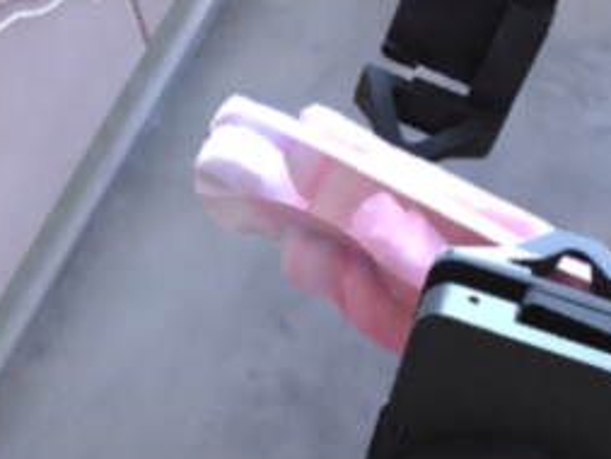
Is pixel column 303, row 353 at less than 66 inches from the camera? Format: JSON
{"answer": true}
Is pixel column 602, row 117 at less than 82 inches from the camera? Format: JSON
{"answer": true}
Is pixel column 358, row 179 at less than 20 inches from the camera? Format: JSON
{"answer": true}
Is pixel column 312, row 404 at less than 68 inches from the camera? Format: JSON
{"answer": true}
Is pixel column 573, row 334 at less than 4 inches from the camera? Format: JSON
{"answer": false}
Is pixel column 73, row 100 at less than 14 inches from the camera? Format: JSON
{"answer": false}
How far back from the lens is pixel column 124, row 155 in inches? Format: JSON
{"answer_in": 35.6}
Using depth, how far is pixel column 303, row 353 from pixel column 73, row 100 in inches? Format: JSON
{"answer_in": 9.5}
